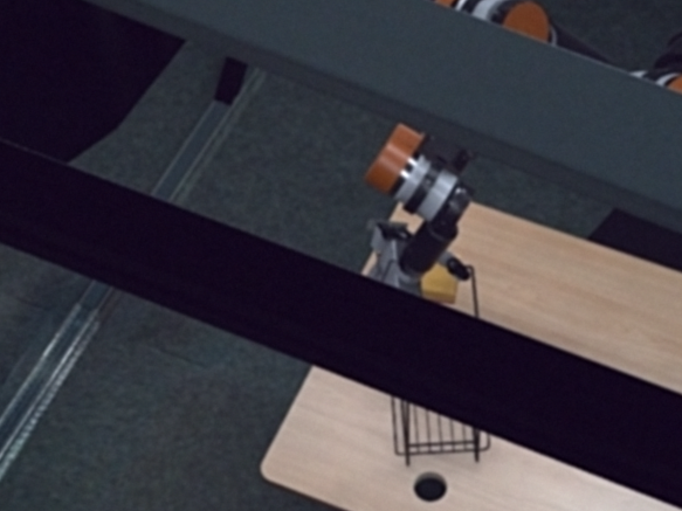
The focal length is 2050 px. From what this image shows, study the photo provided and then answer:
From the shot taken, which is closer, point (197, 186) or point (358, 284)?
point (358, 284)

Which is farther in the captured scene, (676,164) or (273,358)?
(273,358)

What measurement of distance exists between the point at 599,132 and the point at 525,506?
1.522 m

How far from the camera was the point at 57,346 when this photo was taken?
12.925 feet

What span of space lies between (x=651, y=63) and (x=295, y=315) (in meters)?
3.200

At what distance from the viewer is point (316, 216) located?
415.2 centimetres

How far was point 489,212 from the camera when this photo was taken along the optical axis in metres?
3.349

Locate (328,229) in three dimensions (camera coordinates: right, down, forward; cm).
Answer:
(-2.6, -5.2, 413.2)

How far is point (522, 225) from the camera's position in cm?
333.2

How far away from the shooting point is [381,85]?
1.627 meters

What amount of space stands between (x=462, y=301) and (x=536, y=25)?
677 millimetres

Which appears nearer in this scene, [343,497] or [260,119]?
[343,497]

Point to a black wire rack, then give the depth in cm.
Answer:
(407, 427), 298.3 cm

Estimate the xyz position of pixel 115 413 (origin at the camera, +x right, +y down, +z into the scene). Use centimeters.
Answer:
(-43.0, 30.1, 390.5)

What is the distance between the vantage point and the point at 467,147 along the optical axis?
1.623m

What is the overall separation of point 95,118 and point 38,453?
29.60 inches

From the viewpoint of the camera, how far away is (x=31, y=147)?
413.6 cm

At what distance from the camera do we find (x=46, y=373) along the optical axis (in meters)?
3.904
